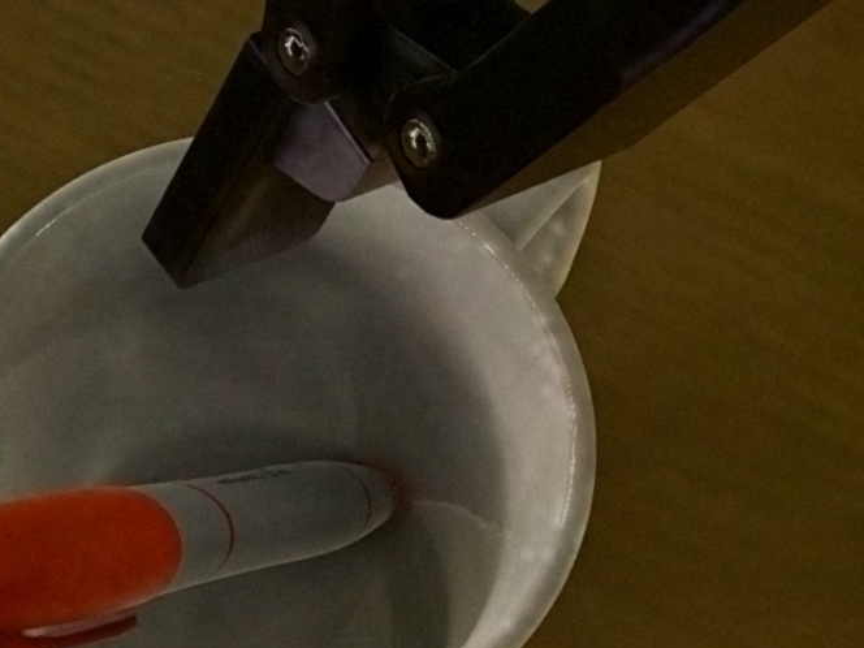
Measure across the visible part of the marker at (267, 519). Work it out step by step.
Real size: about 1.5 cm
Edges: (255, 470), (279, 564)
Size in pixels = sqrt((279 - 255)^2 + (564 - 470)^2) = 97 px
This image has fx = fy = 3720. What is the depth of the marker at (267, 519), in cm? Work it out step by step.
Depth = focal length * real size / size in pixels = 3720 * 1.5 / 97 = 57.5 cm
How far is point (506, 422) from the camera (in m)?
0.546
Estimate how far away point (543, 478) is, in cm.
53.0
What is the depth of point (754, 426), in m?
0.621
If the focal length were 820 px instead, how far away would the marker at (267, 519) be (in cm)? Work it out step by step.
Depth = focal length * real size / size in pixels = 820 * 1.5 / 97 = 12.7 cm
